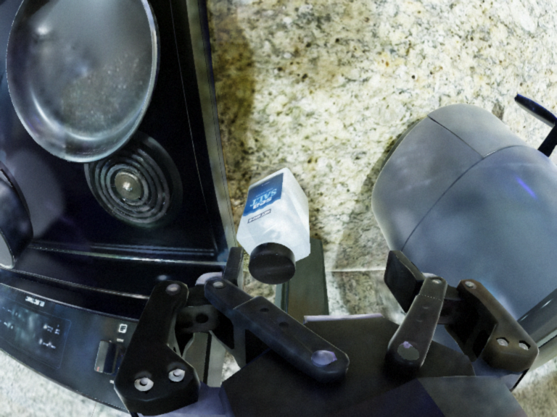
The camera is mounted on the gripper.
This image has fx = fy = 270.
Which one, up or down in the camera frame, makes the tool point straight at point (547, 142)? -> Up
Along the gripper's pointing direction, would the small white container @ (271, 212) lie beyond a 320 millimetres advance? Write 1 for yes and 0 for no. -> 0
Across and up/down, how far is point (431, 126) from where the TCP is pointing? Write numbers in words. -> Right by one hundred seventy-two millimetres / up by ninety-two millimetres
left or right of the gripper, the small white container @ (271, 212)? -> Left
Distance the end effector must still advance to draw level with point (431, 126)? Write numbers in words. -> One hundred fifty-one millimetres
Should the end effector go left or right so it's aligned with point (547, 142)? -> Right
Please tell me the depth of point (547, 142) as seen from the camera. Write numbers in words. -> Two hundred six millimetres
